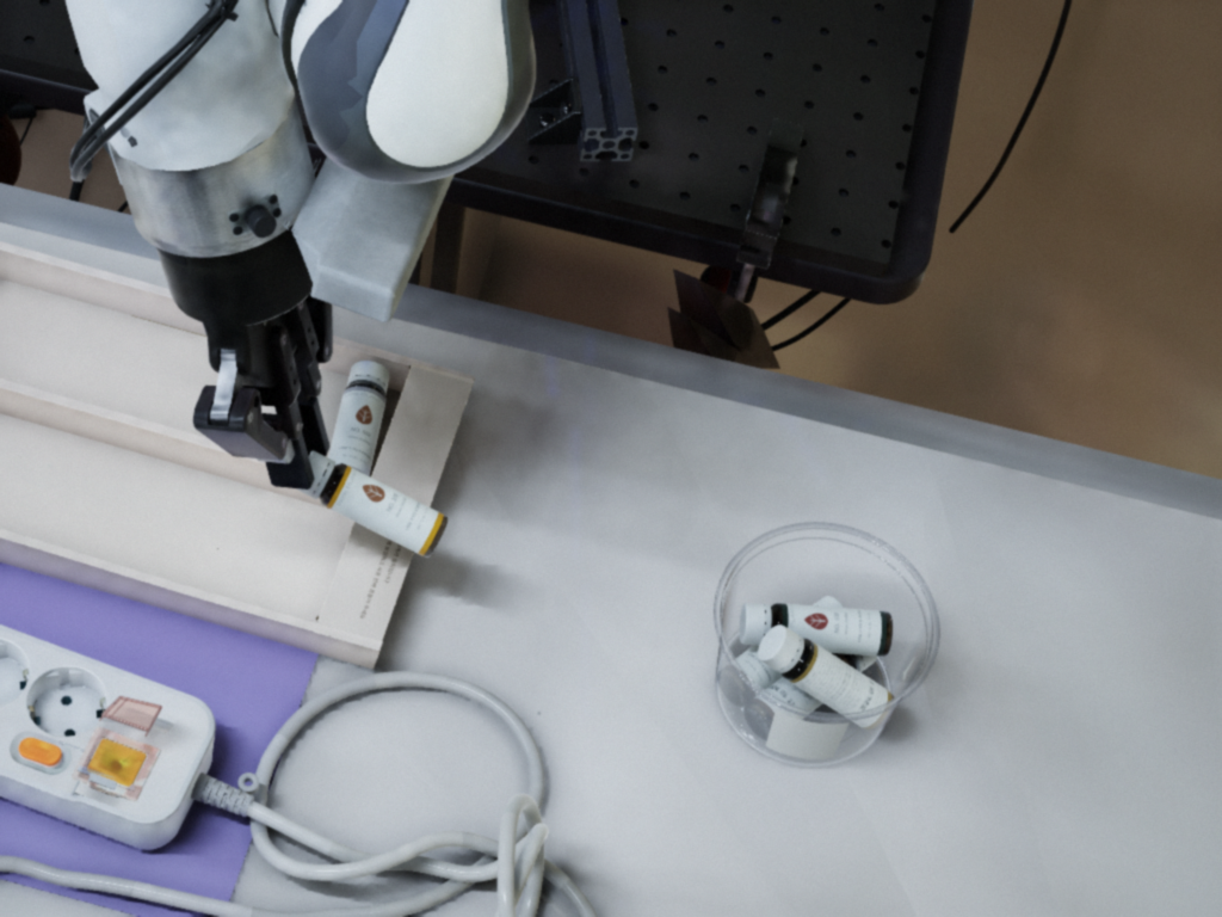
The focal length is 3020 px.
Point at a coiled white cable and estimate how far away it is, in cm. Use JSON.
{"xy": [518, 859], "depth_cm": 143.9}
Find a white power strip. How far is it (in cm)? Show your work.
Pixel: (51, 725)
Edge pixels: (84, 827), (140, 676)
Size in the image = sqrt((140 - 84)^2 + (827 - 676)^2) = 161 px
True size: about 8.0 cm
Distance from the camera = focal length * true size / size in the image = 3020 * 8.0 / 161 = 150.1 cm
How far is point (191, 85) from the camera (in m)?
1.320
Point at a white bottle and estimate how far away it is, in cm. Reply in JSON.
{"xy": [841, 684], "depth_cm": 156.6}
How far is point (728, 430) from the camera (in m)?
1.701
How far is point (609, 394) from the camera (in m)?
1.705
